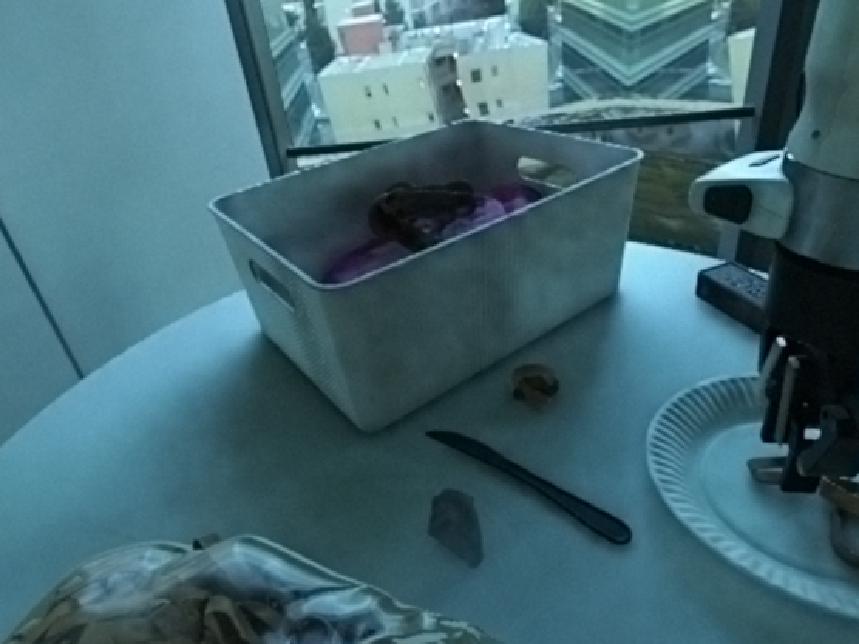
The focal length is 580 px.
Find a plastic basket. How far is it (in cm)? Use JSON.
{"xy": [493, 283], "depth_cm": 52.8}
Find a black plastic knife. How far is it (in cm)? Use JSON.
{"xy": [578, 511], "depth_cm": 42.1}
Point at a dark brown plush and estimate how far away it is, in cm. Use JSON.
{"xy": [437, 201], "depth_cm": 62.3}
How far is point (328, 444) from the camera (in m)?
0.517
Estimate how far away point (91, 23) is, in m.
1.057
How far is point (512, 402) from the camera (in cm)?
53.5
